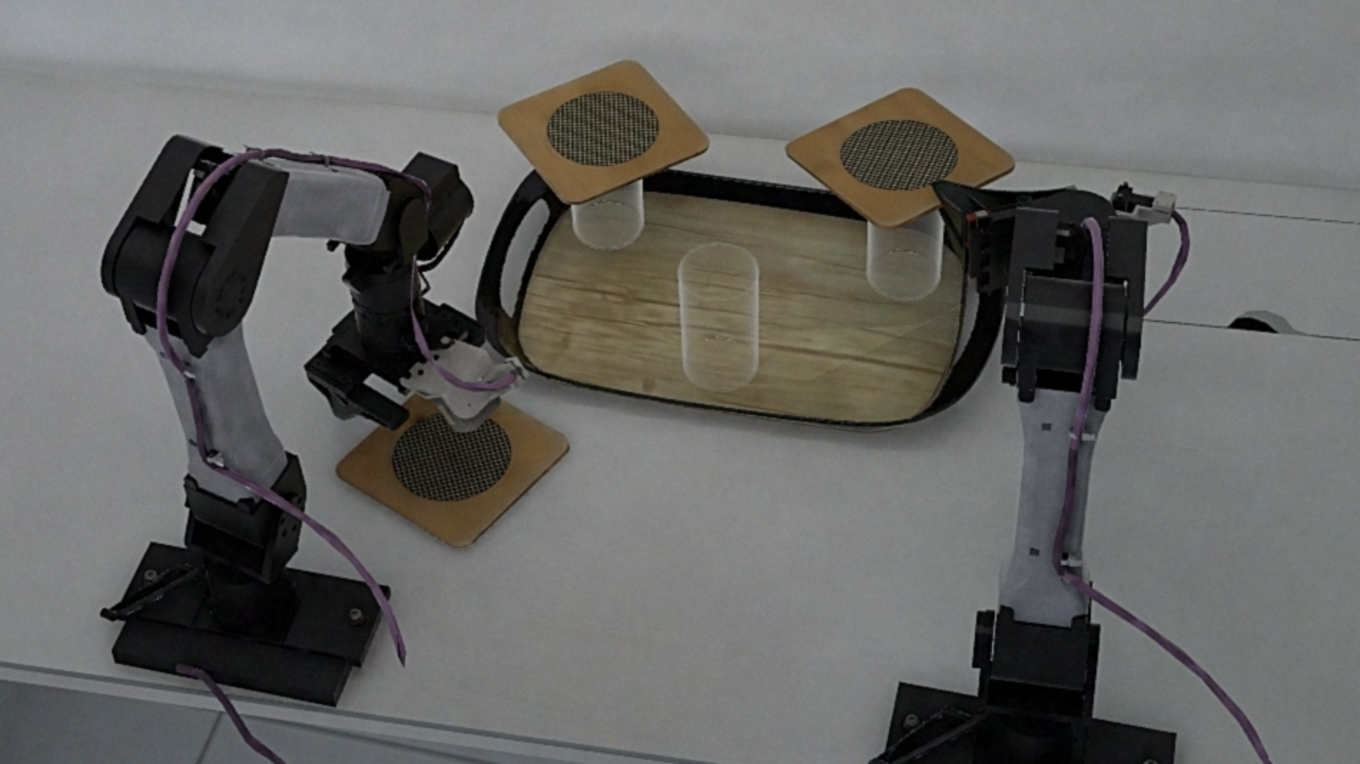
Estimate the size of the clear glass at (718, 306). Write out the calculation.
Actual span ≈ 13.1 cm
Edge pixels: (718, 241), (718, 390)
Apparent span = 390 - 241 = 149 px
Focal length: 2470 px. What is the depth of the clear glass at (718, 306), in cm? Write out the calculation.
Distance = focal length * actual span / apparent span = 2470 * 13.1 / 149 = 217.2 cm
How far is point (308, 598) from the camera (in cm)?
198.0
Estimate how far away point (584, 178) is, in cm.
218.4
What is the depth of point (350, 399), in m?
2.05
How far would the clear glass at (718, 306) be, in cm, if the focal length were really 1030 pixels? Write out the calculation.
Distance = focal length * actual span / apparent span = 1030 * 13.1 / 149 = 90.6 cm
